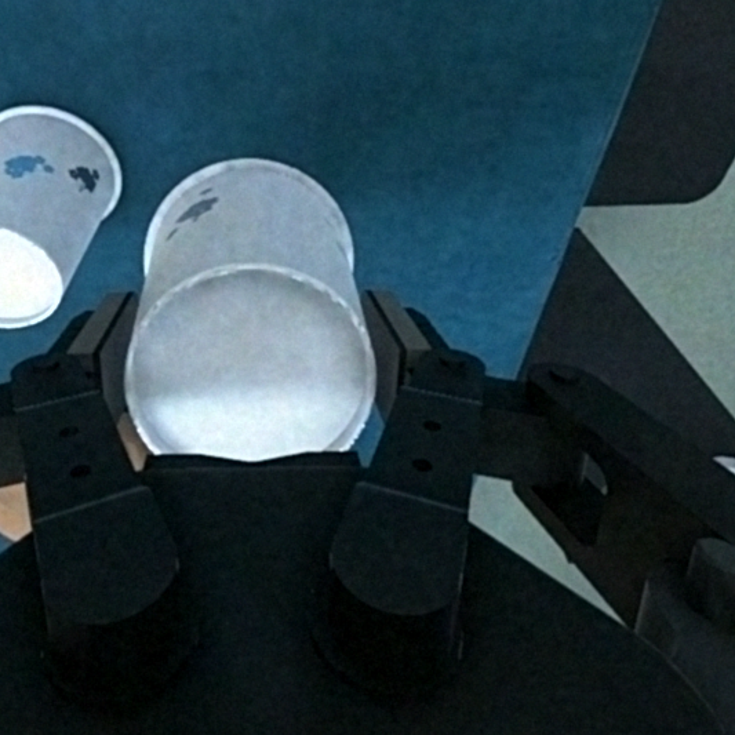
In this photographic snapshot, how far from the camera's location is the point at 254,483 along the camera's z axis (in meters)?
0.080

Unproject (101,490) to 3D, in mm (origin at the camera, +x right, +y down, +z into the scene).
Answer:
(-32, 13, 66)

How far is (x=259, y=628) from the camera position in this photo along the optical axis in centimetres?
6.2

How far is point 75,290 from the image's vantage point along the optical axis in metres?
0.316

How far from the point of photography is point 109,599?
52mm

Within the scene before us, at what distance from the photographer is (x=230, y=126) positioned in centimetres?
25.6

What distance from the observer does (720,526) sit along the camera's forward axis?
83mm

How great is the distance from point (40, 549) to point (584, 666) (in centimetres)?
5.2

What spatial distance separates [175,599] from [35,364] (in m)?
0.060

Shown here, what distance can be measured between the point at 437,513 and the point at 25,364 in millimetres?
77

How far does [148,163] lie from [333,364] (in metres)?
0.198

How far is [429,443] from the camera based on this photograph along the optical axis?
0.082 m

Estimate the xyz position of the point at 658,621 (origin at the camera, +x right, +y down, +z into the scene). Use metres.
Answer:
(0.031, 0.027, 0.081)

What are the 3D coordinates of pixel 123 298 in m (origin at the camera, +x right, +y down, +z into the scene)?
(-0.060, -0.017, 0.130)

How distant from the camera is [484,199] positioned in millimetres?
320

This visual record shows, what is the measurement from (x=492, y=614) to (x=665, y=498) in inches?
1.31

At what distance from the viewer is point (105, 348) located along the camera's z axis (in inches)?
4.32
